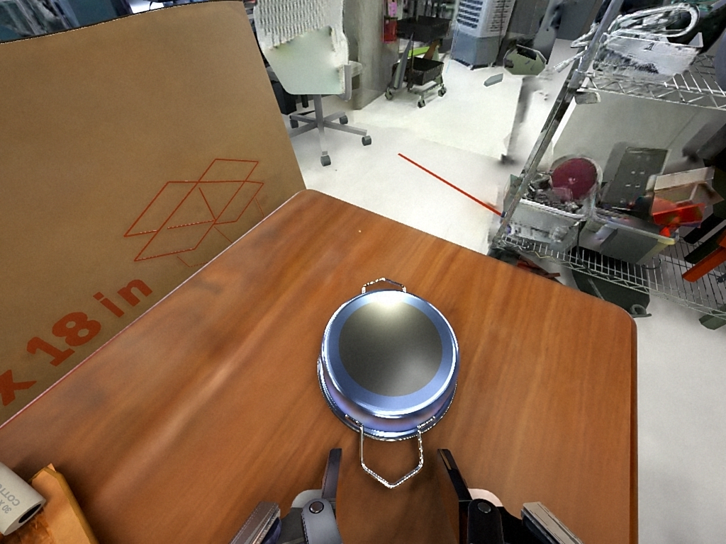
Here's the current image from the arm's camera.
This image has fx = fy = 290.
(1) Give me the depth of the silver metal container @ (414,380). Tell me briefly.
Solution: The estimated depth of the silver metal container @ (414,380) from the camera is 16.6 cm.
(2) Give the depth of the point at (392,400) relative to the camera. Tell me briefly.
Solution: Along the camera's viewing axis, the point at (392,400) is 15.9 cm out.
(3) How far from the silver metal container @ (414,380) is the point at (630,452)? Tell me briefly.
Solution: The Euclidean distance from the point at (630,452) to the silver metal container @ (414,380) measures 13.9 cm.
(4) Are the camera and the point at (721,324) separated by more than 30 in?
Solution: Yes
